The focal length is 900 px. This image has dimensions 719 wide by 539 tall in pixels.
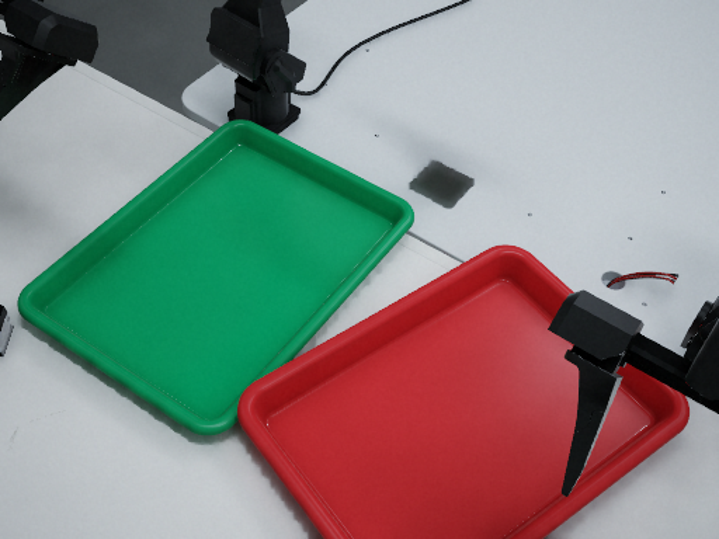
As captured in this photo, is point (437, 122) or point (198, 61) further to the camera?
point (198, 61)

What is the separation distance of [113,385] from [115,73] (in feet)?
5.33

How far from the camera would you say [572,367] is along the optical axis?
86.3cm

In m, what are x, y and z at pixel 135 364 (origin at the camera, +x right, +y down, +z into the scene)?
(-0.208, 0.088, 0.839)

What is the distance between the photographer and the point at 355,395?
83.0 cm

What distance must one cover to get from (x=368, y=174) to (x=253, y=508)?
432 millimetres

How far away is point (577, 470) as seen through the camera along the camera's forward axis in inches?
18.74

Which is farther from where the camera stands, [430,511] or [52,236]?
[52,236]

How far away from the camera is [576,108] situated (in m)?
1.14

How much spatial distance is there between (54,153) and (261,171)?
23.7 centimetres

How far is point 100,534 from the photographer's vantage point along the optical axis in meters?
0.74

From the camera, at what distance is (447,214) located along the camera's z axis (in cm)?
100.7

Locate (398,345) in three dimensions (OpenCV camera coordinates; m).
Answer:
(0.037, 0.074, 0.868)

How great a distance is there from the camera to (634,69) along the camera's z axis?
1.20 metres

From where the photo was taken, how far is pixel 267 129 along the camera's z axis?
1.02 meters

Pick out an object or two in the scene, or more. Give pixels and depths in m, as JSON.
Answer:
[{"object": "green tray", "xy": [180, 315], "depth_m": 0.879}]

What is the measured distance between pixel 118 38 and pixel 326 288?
170.8 centimetres

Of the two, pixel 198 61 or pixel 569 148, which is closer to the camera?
pixel 569 148
